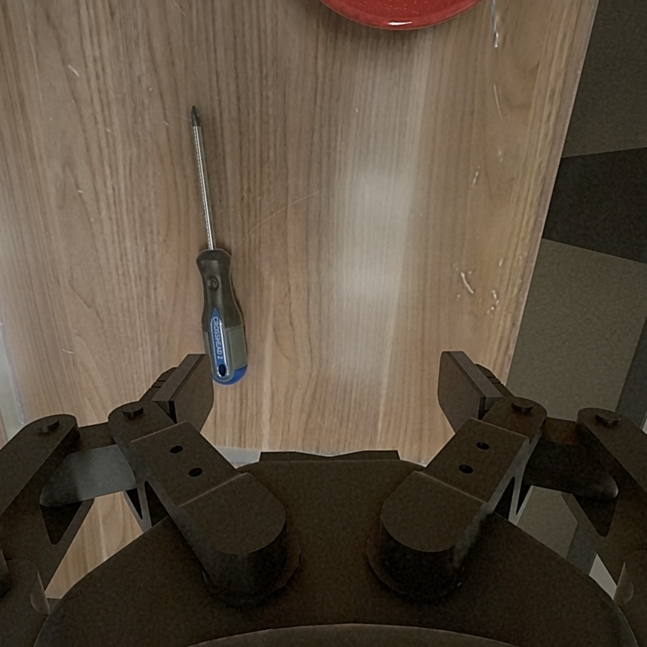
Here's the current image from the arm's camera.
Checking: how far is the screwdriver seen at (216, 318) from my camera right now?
12.3 inches
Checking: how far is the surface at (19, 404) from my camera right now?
14.9 inches
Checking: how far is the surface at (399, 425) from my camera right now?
14.9 inches
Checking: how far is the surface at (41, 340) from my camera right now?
14.0 inches
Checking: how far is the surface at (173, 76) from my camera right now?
11.3 inches
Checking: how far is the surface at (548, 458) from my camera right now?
3.9 inches
